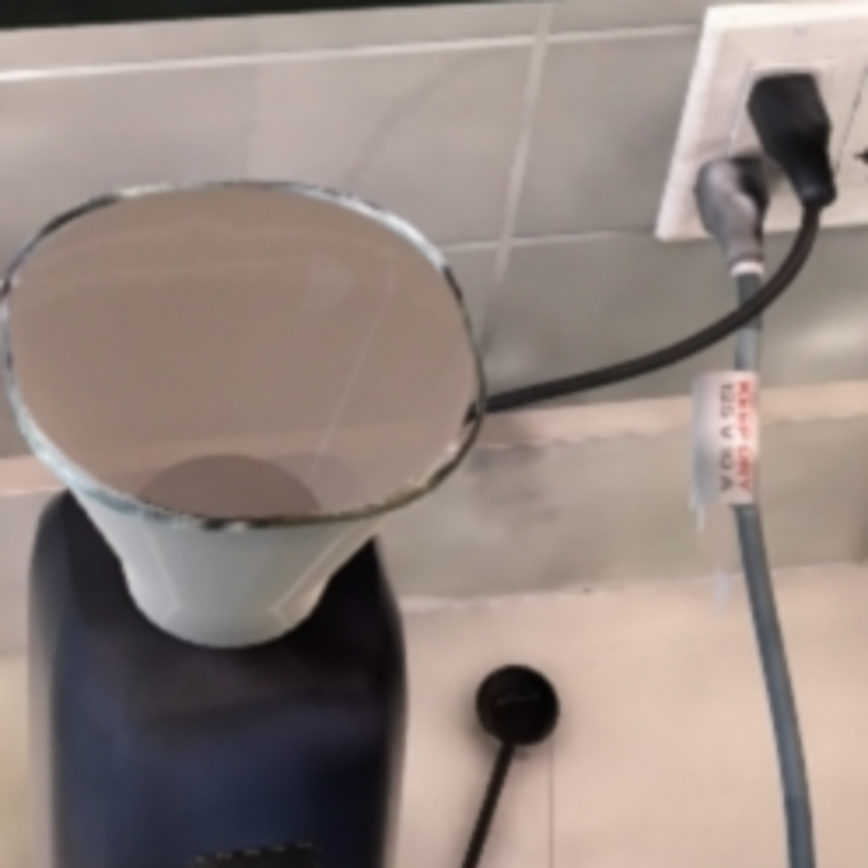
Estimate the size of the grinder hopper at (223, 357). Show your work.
Actual size ≈ 14.5 cm
Edge pixels: (4, 357), (482, 357)
Size in pixels = 482 - 4 = 478 px
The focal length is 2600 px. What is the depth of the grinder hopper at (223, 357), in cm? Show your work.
Depth = focal length × actual size / size in pixels = 2600 × 14.5 / 478 = 78.9 cm
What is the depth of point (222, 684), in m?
0.838
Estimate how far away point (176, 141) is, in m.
0.943
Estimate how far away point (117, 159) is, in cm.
94.5
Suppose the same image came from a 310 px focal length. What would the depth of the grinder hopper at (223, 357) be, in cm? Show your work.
Depth = focal length × actual size / size in pixels = 310 × 14.5 / 478 = 9.4 cm
